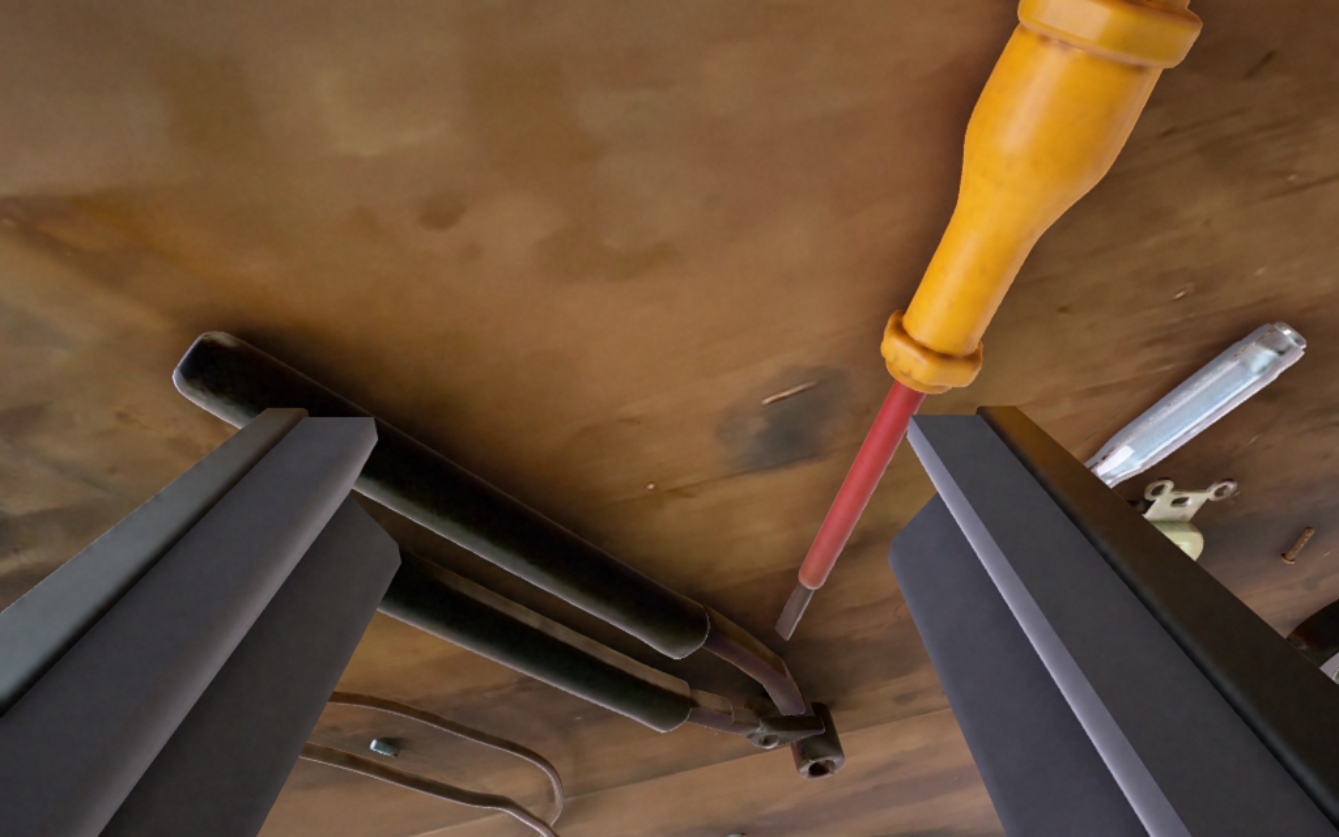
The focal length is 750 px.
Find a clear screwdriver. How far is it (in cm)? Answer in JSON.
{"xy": [1219, 391], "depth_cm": 21.6}
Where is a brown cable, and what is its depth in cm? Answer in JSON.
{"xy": [475, 798], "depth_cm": 24.8}
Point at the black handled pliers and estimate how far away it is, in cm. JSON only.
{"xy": [540, 543], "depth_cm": 21.0}
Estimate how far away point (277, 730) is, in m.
0.063
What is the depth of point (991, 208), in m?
0.157
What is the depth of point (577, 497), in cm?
22.1
